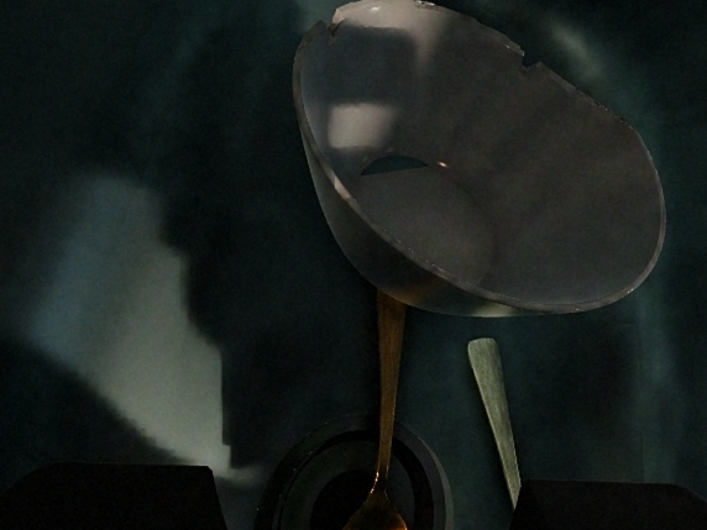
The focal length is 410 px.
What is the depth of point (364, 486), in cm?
19.5
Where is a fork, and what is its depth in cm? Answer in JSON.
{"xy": [492, 400], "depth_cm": 21.6}
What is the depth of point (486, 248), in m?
0.23
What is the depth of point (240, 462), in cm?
16.7
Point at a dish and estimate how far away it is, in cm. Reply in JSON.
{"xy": [567, 209], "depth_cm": 20.9}
